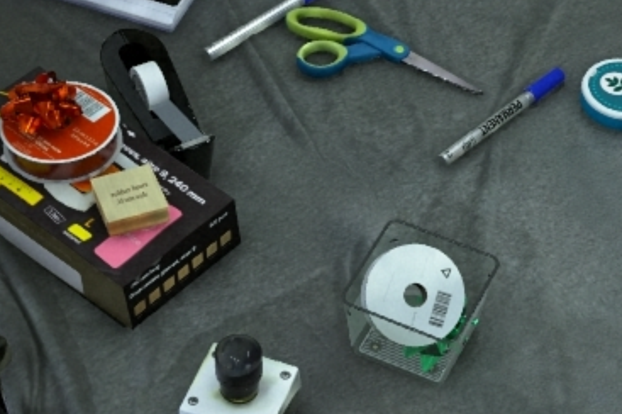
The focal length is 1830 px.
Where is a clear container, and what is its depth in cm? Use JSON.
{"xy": [407, 346], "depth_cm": 146.6}
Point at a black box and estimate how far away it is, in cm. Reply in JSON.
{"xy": [77, 226], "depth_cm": 150.5}
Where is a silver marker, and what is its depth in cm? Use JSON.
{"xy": [209, 51], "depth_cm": 170.8}
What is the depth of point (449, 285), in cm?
148.5
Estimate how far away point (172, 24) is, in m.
1.73
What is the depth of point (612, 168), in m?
1.67
